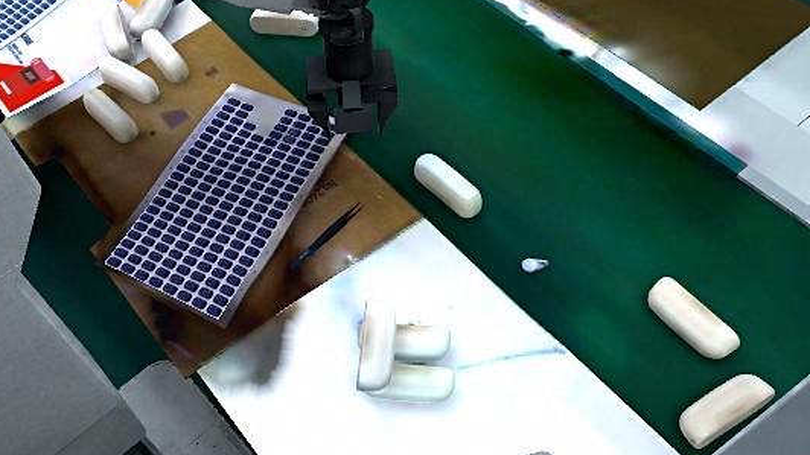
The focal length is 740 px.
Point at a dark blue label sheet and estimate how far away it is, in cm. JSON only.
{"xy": [253, 203], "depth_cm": 100.7}
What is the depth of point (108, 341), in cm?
180.4
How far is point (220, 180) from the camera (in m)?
1.037
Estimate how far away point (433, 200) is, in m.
0.998
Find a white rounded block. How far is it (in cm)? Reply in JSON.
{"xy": [117, 23], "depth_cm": 117.9}
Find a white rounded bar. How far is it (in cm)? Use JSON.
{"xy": [688, 312], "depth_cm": 84.5}
